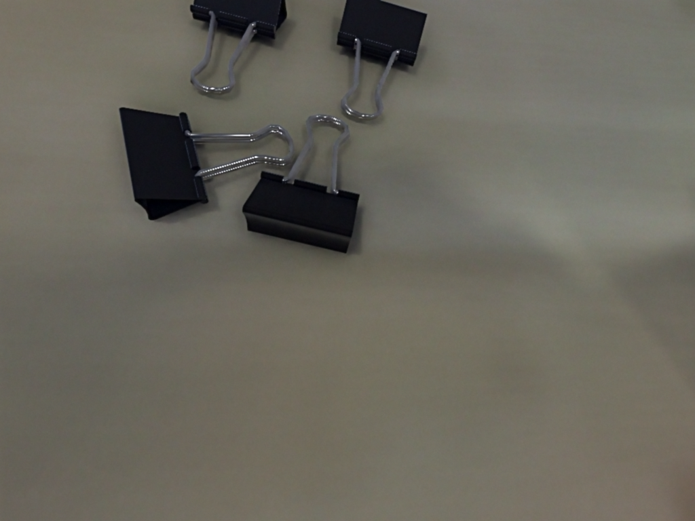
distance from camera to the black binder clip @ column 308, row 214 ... 0.08 m
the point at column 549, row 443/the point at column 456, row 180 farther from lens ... the point at column 456, row 180
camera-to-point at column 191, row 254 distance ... 0.08 m
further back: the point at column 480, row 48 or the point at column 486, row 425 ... the point at column 480, row 48
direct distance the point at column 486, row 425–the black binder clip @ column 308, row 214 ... 0.06 m
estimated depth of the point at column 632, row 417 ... 0.08 m
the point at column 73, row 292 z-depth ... 0.07 m
